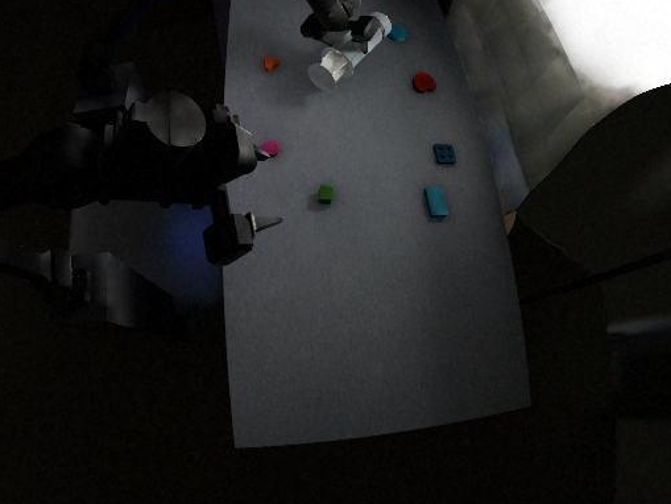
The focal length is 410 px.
Looking through the camera, the teal block @ (440, 211) is about 83.7 centimetres away.
The estimated distance from the syringe @ (340, 53) to the teal block @ (440, 211) is 40.1 centimetres.
Looking at the spot at pixel (230, 252) and the syringe @ (340, 53), the one further back is the syringe @ (340, 53).
Between the spot at pixel (485, 166) and the spot at pixel (343, 313), the more distant from the lens is the spot at pixel (485, 166).
The range from the camera to the spot at pixel (485, 360) is 77.8 centimetres.
Between the spot at pixel (27, 251) and the spot at pixel (330, 89), the object deeper in the scene is the spot at pixel (330, 89).
Looking through the camera, the spot at pixel (85, 168) is about 30.8 centimetres away.
